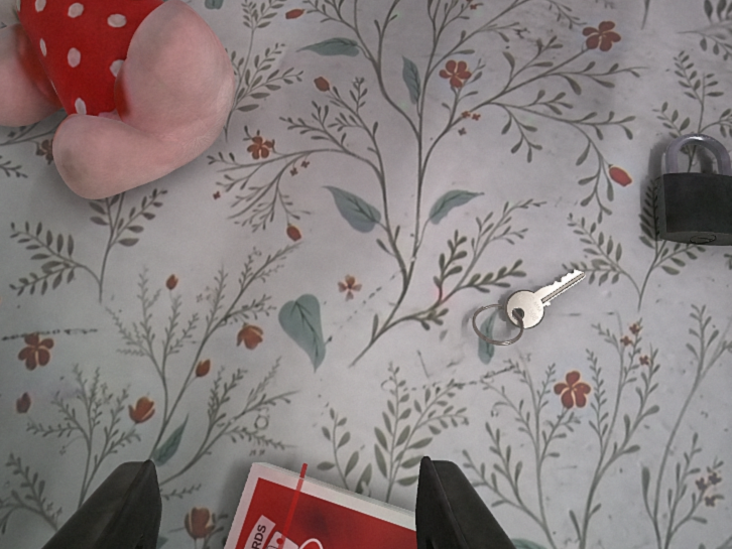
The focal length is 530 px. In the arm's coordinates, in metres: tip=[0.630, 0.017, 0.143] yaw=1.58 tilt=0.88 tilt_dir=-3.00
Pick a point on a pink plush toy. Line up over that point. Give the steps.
Pink plush toy: pixel (114, 136)
Going straight down, the gripper lands at: (348, 474)
Offset right in the picture ≈ -0.092 m
Offset up in the picture ≈ 0.129 m
Picture right, in the arm's axes = (cos(yaw), sin(yaw)) = (cos(1.58), sin(1.58)) = (-0.009, 1.000)
Picture up, in the arm's axes = (-sin(yaw), cos(yaw)) = (-1.000, -0.009)
Move = offset right × picture right + offset up × picture up = -0.092 × (-0.009, 1.000) + 0.129 × (-1.000, -0.009) = (-0.128, -0.093) m
New position = tip + move = (0.630, 0.017) + (-0.128, -0.093) = (0.502, -0.076) m
Length of the move = √((-0.128)² + (-0.093)²) = 0.158 m
Lined up before the move (within 0.02 m)? 0.158 ≥ 0.02, so no
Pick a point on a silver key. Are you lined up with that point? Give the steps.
Silver key: pixel (535, 304)
Going straight down, the gripper lands at: (348, 474)
Offset right in the picture ≈ 0.079 m
Offset up in the picture ≈ 0.068 m
Picture right, in the arm's axes = (cos(yaw), sin(yaw)) = (cos(1.58), sin(1.58)) = (-0.009, 1.000)
Picture up, in the arm's axes = (-sin(yaw), cos(yaw)) = (-1.000, -0.009)
Move = offset right × picture right + offset up × picture up = 0.079 × (-0.009, 1.000) + 0.068 × (-1.000, -0.009) = (-0.069, 0.078) m
New position = tip + move = (0.630, 0.017) + (-0.069, 0.078) = (0.561, 0.095) m
Length of the move = √((-0.069)² + 0.078²) = 0.104 m
Lined up (within 0.02 m)? 0.104 ≥ 0.02, so no
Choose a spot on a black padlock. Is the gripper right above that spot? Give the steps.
Black padlock: pixel (685, 210)
Going straight down, the gripper lands at: (348, 474)
Offset right in the picture ≈ 0.141 m
Offset up in the picture ≈ 0.106 m
Picture right, in the arm's axes = (cos(yaw), sin(yaw)) = (cos(1.58), sin(1.58)) = (-0.009, 1.000)
Picture up, in the arm's axes = (-sin(yaw), cos(yaw)) = (-1.000, -0.009)
Move = offset right × picture right + offset up × picture up = 0.141 × (-0.009, 1.000) + 0.106 × (-1.000, -0.009) = (-0.107, 0.140) m
New position = tip + move = (0.630, 0.017) + (-0.107, 0.140) = (0.523, 0.157) m
Length of the move = √((-0.107)² + 0.140²) = 0.176 m
Lined up (within 0.02 m)? 0.176 ≥ 0.02, so no
